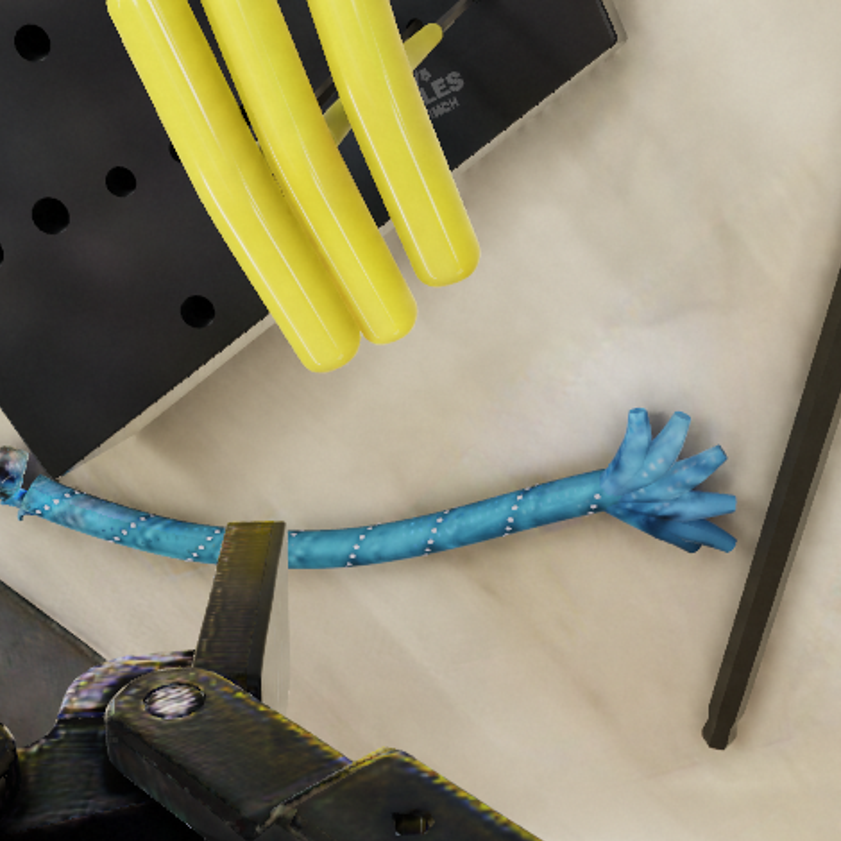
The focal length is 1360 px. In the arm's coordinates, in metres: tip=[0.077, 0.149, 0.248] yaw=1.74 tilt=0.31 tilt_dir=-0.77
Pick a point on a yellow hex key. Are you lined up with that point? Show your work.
Yellow hex key: pixel (176, 45)
Where the gripper would land: (704, 75)
Offset right in the picture ~ -0.088 m
Offset up in the picture ~ 0.034 m
Picture right, in the arm's axes = (cos(yaw), sin(yaw)) = (cos(1.74), sin(1.74)) = (-0.168, 0.986)
Picture up, in the arm's axes = (-sin(yaw), cos(yaw)) = (-0.986, -0.168)
Move = offset right * picture right + offset up * picture up = -0.088 * (-0.168, 0.986) + 0.034 * (-0.986, -0.168) = (-0.019, -0.092) m
New position = tip + move = (0.077, 0.149) + (-0.019, -0.092) = (0.058, 0.057) m
Distance to move = sqrt((-0.019)**2 + (-0.092)**2) = 0.094 m
Lined up (within 0.02 m)? 0.094 >= 0.02, so no
